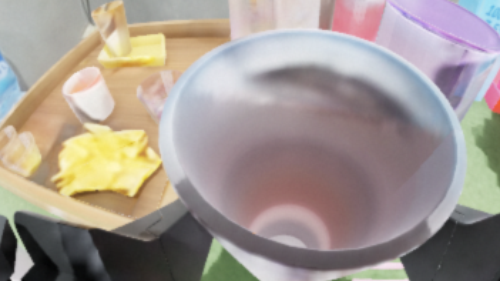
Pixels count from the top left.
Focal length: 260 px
With respect to the fingers, the yellow tub located at (x=144, y=50) is located on the left.
The gripper's remaining advance to be level with the yellow tub located at (x=144, y=50) is 355 millimeters.
The vertical component of the yellow tub located at (x=144, y=50)'s offset from the gripper axis, in the wrist image, is 86 millimeters up.
